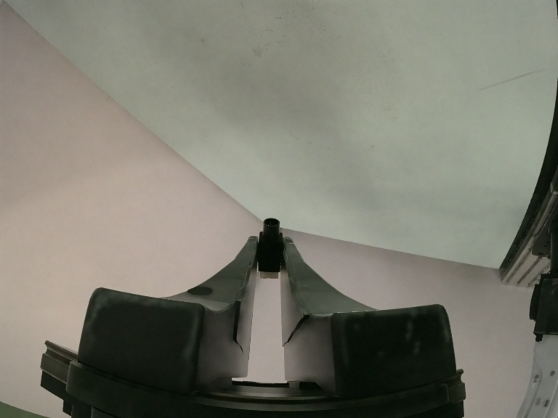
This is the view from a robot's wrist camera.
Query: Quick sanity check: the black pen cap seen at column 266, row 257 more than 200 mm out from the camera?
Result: No
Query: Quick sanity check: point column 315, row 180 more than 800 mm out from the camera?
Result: No
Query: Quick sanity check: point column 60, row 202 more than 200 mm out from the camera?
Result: Yes
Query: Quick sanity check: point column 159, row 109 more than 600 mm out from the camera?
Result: No
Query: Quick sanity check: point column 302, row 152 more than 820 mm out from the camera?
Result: No
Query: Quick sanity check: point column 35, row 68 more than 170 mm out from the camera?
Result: Yes
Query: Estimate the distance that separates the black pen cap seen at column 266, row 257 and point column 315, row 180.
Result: 298 mm
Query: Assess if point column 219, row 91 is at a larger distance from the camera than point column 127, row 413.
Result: Yes
